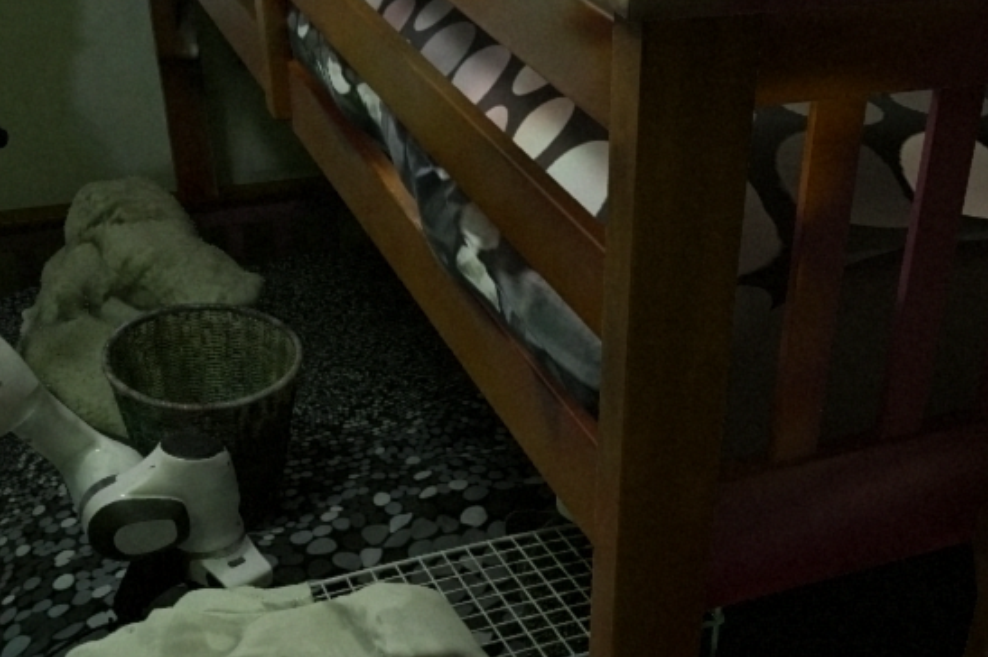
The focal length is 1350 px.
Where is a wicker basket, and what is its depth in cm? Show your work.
Location: (259, 414)
Opposite edges: (114, 393), (290, 423)
Apparent span = √((290 - 114)² + (423 - 393)²) = 179 px
Physical span ≈ 24.4 cm
Distance = focal length × physical span / apparent span = 1350 × 24.4 / 179 = 184.0 cm
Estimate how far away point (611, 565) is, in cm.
93.8
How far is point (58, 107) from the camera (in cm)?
264.7
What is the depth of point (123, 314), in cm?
247.8
